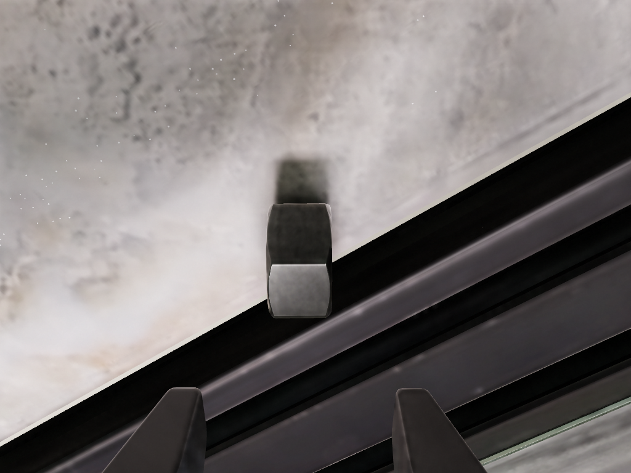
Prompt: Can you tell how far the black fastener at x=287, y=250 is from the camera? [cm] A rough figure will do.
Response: 11

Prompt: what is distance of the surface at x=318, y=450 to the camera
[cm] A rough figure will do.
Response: 16

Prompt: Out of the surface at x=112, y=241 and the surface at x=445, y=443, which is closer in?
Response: surface at x=445, y=443

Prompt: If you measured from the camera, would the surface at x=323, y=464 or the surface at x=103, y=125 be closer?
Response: surface at x=103, y=125

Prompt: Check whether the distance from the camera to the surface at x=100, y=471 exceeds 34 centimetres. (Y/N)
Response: N.

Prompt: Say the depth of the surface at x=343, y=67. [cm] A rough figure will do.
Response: 11

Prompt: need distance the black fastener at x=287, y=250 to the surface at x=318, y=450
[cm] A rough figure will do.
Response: 7

